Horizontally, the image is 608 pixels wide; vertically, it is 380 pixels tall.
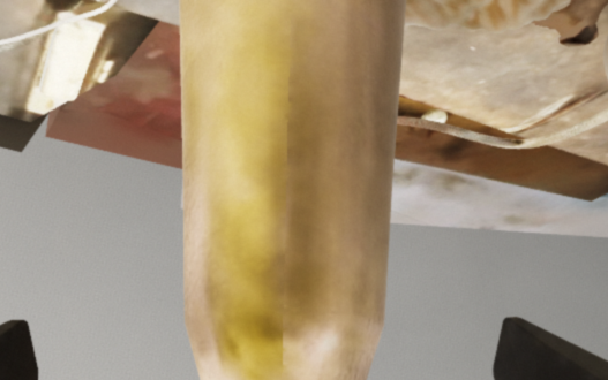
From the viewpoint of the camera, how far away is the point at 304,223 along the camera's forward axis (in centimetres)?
12.2

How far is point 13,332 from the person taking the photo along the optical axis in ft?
0.339

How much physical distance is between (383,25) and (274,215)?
0.056 m

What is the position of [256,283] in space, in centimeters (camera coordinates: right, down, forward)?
(-0.9, 1.9, 11.9)

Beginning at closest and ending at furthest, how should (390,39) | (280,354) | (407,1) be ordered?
1. (280,354)
2. (390,39)
3. (407,1)

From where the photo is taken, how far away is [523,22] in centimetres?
47.6

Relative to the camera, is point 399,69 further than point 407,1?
No

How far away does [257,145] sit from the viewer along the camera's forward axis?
127mm

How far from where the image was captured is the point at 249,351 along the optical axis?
0.388 ft

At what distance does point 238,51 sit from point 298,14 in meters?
0.016

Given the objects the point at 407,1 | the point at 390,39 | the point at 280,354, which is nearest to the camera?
the point at 280,354

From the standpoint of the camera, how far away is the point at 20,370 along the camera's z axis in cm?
10.6

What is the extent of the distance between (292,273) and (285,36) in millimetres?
52

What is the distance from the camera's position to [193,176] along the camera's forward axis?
5.34 inches

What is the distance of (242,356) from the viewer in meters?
0.119

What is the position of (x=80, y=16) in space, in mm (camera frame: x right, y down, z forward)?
(-191, -148, 515)

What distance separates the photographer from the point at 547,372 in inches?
3.78

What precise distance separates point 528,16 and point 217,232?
0.428 m

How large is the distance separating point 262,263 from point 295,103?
35 mm

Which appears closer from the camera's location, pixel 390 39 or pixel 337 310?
pixel 337 310

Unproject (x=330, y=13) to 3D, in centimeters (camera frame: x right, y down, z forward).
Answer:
(0.6, -4.0, 13.5)

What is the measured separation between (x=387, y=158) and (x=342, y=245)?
28mm

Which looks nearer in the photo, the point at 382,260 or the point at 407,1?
the point at 382,260
